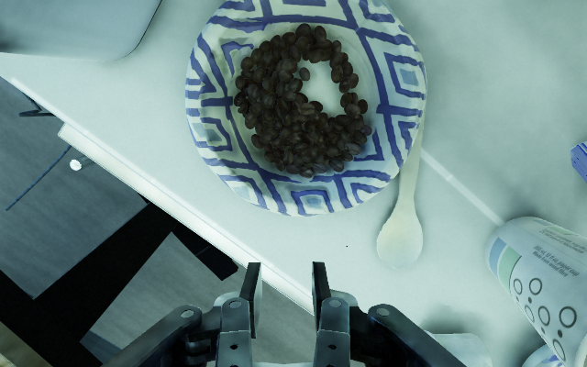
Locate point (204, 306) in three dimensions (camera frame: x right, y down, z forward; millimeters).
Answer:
(-354, 493, 1313)

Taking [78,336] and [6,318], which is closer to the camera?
[6,318]

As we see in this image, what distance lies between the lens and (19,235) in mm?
1228

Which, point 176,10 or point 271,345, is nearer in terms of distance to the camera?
point 176,10

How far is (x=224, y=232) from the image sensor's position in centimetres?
27.3

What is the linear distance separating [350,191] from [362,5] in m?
0.114

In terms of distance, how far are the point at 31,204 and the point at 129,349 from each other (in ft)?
4.579

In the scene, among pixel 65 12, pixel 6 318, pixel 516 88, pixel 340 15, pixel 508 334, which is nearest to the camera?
pixel 65 12

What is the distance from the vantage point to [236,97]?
23.1 cm

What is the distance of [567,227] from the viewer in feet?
0.882

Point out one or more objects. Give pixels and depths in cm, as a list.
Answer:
- cream spoon (391, 245): 27.2 cm
- patterned bowl (239, 163): 22.9 cm

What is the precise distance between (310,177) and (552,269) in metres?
0.164

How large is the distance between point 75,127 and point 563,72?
0.359 m

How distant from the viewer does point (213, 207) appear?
0.267 m

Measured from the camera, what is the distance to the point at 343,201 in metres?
0.224

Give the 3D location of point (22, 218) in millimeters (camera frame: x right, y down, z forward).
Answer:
(-996, 130, 1208)

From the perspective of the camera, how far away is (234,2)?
18.9cm

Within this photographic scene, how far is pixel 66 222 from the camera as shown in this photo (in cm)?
121.1
